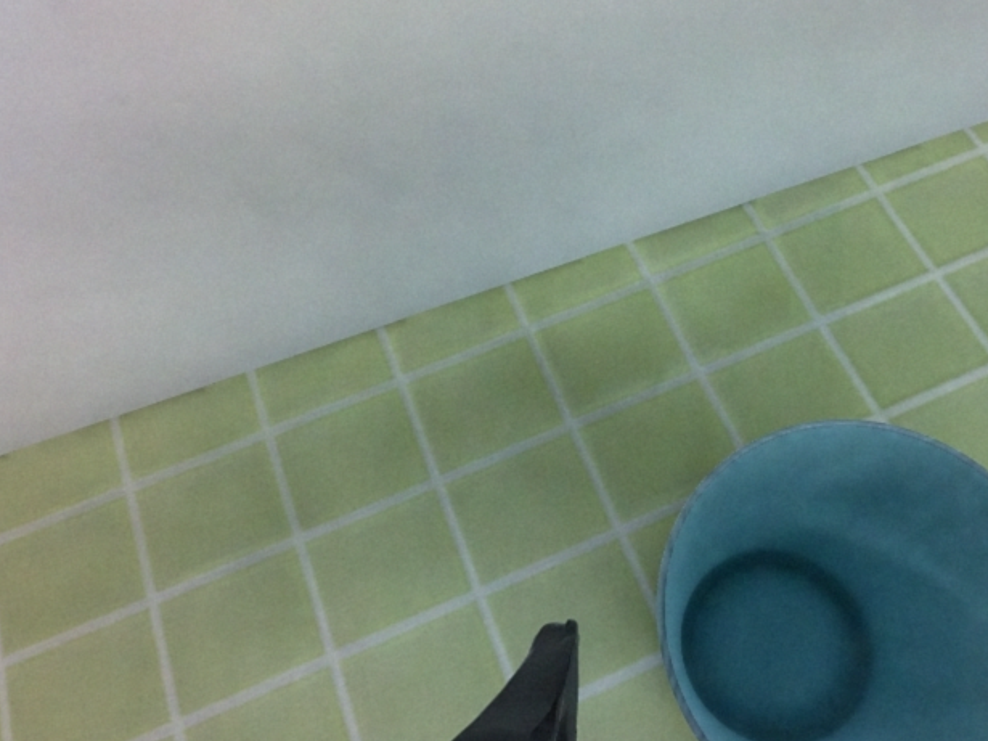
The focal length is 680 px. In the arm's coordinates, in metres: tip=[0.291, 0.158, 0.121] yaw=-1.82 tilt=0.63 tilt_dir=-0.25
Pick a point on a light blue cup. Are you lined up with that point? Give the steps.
Light blue cup: pixel (834, 577)
Spot straight below the gripper: (775, 681)
Offset right in the picture ≈ 0.019 m
Offset up in the picture ≈ 0.030 m
Picture right, in the arm's axes = (cos(yaw), sin(yaw)) = (cos(-1.82), sin(-1.82)) = (-0.247, -0.969)
Picture up, in the arm's axes = (-sin(yaw), cos(yaw)) = (0.969, -0.247)
Move = offset right · picture right + offset up · picture up = 0.019 · (-0.247, -0.969) + 0.030 · (0.969, -0.247) = (0.024, -0.026) m
Goal = tip + move = (0.291, 0.158) + (0.024, -0.026) = (0.315, 0.132) m
Distance to move = √(0.024² + (-0.026)²) = 0.035 m
Lined up (within 0.02 m)? 0.035 ≥ 0.02, so no
